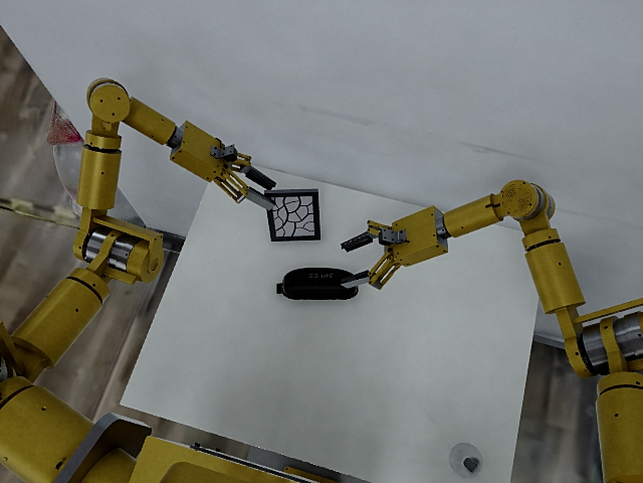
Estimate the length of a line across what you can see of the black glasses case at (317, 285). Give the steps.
Physical size ≈ 7.0 cm
Opposite edges: (317, 267), (317, 299)
Apparent size = 299 - 267 = 32 px
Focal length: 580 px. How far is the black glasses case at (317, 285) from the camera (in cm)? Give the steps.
Distance from the camera = focal length * physical size / apparent size = 580 * 7.0 / 32 = 126.9 cm
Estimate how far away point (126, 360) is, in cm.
200.7
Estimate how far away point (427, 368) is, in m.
1.232
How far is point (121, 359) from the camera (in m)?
2.009
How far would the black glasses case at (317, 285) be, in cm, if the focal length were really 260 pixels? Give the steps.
Distance from the camera = focal length * physical size / apparent size = 260 * 7.0 / 32 = 56.9 cm
